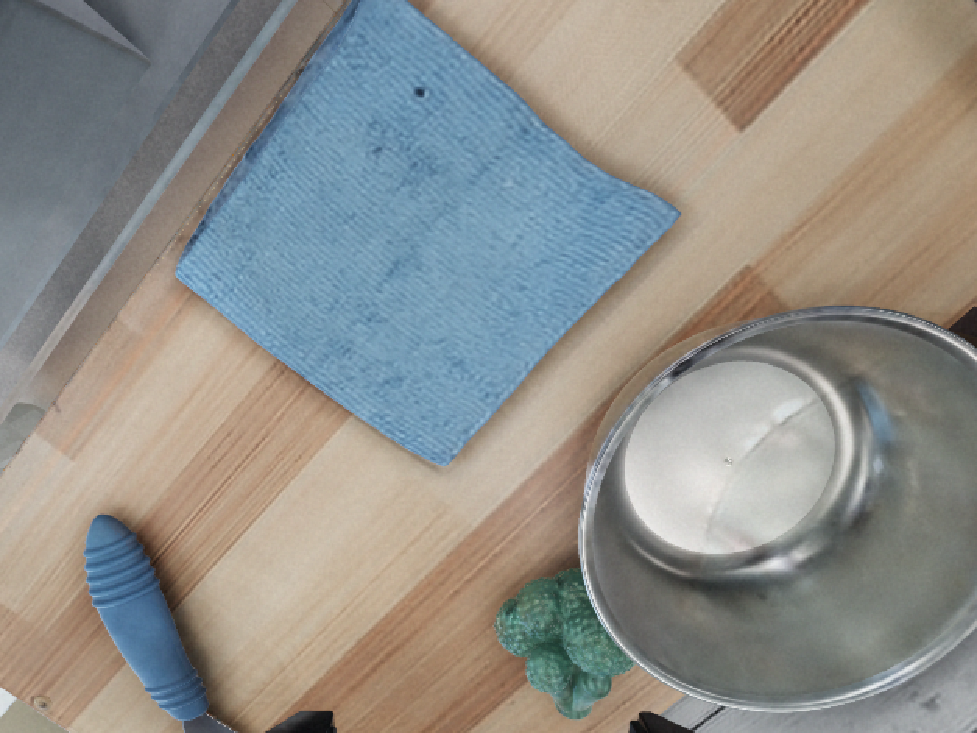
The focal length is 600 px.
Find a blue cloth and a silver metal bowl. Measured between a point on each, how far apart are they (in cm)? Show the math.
Blue cloth: pixel (446, 228), depth ~ 18.1 cm
Silver metal bowl: pixel (781, 465), depth ~ 20.7 cm
Difference in the image plane ~ 13.7 cm
Depth difference = 20.7 - 18.1 = 2.6 cm
Distance = sqrt(difference in the image plane**2 + depth difference**2) = sqrt(13.7**2 + 2.6**2) = 13.9 cm
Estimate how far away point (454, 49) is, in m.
0.168
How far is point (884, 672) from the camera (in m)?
0.174
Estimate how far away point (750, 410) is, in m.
0.202
